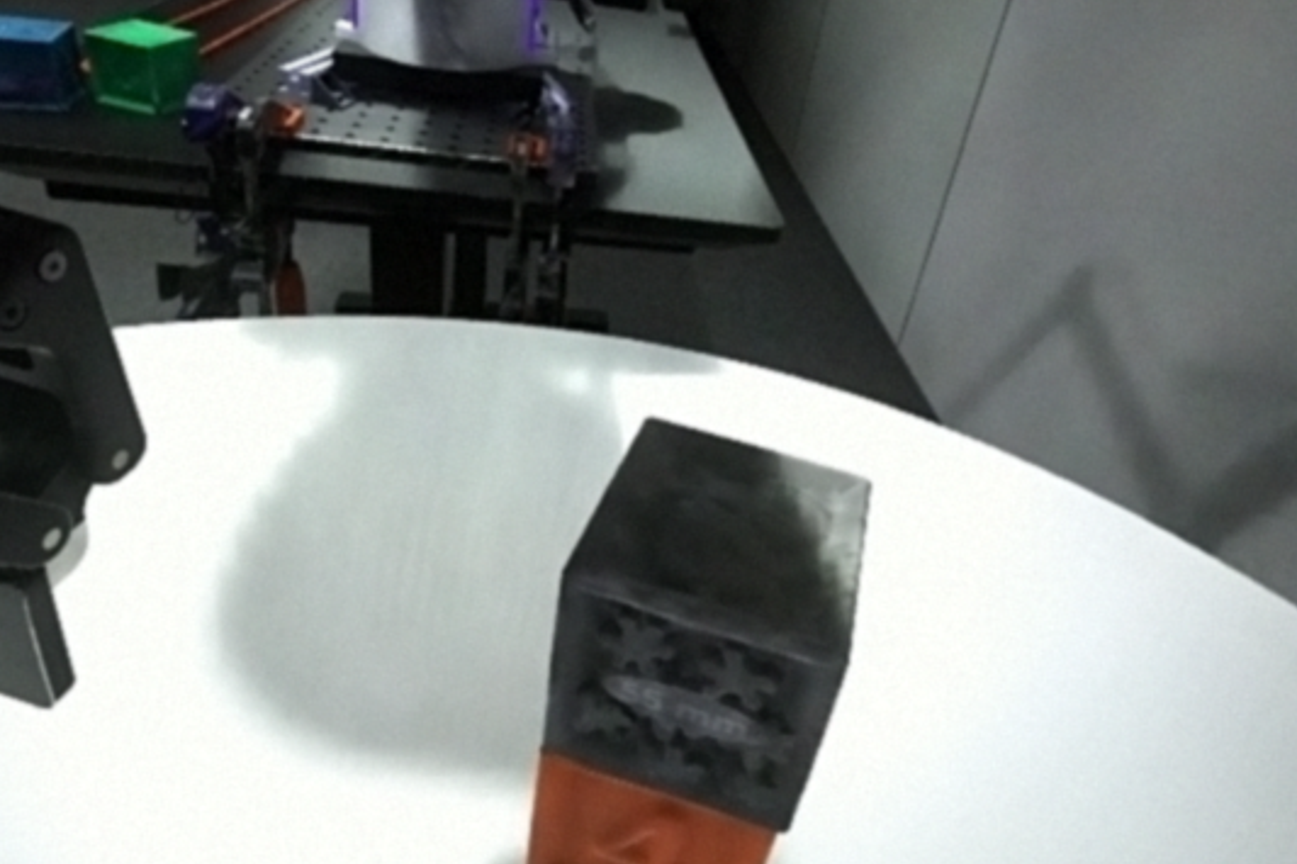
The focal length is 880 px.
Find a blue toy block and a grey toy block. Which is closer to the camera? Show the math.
Blue toy block: pixel (13, 69), depth ≈ 62.4 cm
Grey toy block: pixel (731, 560), depth ≈ 17.2 cm
Comparison: 17.2 < 62.4
Closer: grey toy block
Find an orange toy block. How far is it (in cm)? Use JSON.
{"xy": [631, 828], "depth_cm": 19.9}
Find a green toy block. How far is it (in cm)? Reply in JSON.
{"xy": [120, 76], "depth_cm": 66.4}
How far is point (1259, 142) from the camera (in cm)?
109.3
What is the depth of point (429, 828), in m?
0.28
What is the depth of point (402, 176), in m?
0.66
